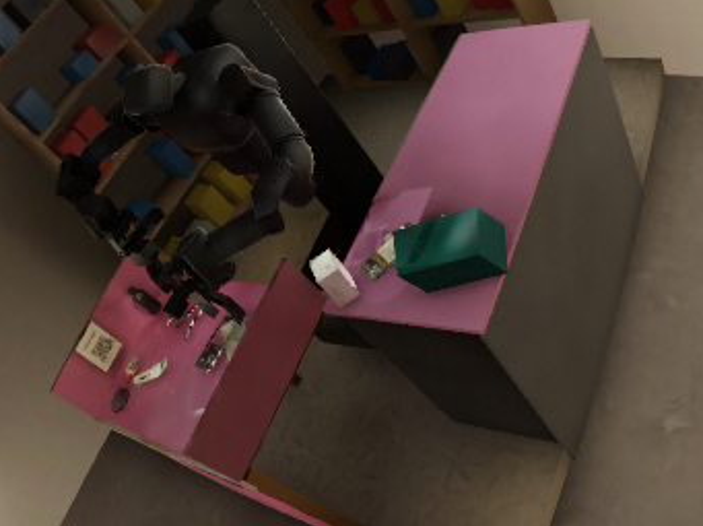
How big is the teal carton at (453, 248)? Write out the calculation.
True span: about 24.6 cm
Opposite edges: (396, 263), (504, 236)
Span in pixels = sqrt((504 - 396)^2 + (263 - 236)^2) = 111 px
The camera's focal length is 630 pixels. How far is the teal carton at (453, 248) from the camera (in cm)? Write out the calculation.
Depth = focal length * true span / span in pixels = 630 * 24.6 / 111 = 139.6 cm
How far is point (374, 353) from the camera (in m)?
2.386
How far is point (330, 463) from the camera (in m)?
2.196
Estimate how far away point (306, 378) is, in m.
2.470
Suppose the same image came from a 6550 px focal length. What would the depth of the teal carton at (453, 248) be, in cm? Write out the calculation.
Depth = focal length * true span / span in pixels = 6550 * 24.6 / 111 = 1451.6 cm
